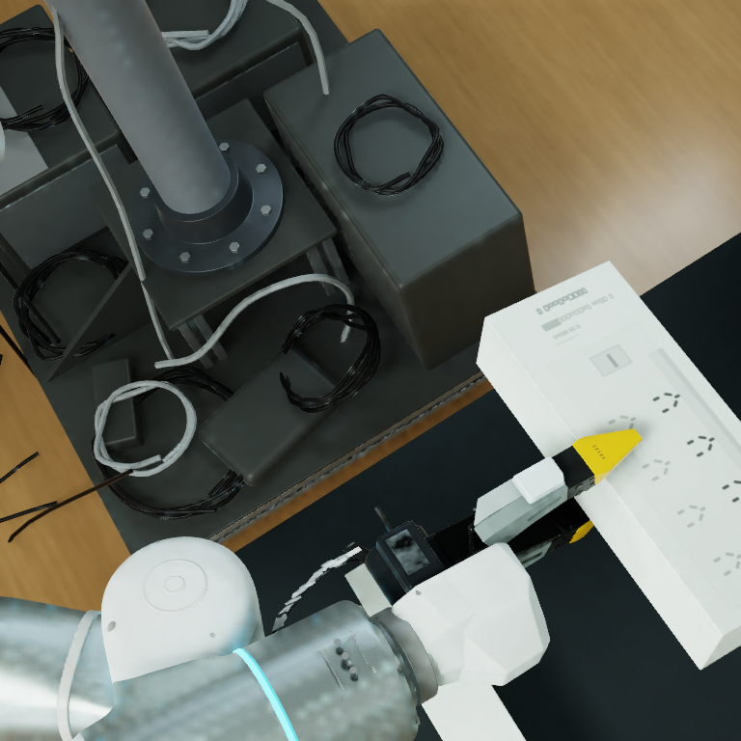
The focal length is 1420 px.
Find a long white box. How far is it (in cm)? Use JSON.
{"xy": [729, 562], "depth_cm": 92.5}
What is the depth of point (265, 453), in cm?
207.5
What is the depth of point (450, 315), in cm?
203.4
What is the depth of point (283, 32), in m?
2.19
